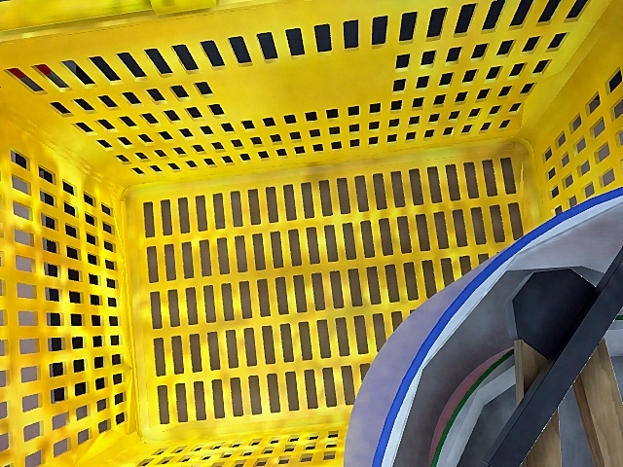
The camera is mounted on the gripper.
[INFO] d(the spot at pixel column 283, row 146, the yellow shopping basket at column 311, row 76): 0.08 m.
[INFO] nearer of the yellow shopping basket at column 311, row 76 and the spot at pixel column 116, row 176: The yellow shopping basket at column 311, row 76.
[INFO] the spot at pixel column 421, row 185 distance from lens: 0.49 m.
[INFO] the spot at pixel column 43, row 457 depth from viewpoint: 0.37 m.
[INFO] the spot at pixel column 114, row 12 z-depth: 0.32 m.
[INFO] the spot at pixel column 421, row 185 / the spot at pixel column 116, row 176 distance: 0.20 m.
